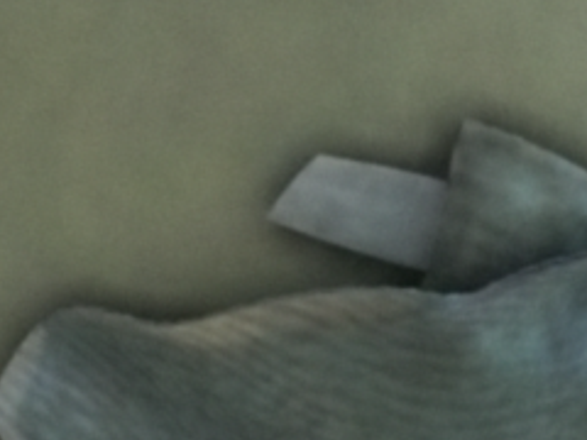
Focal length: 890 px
Give the depth of the spot at (121, 79) relative to the camera. Report lengths in inches.
=> 9.1 inches
So how far away from us is the spot at (429, 116) in this picture, in inches?
=> 9.2 inches
What depth does the camera see the spot at (429, 411) at, in inches?
=> 8.6 inches
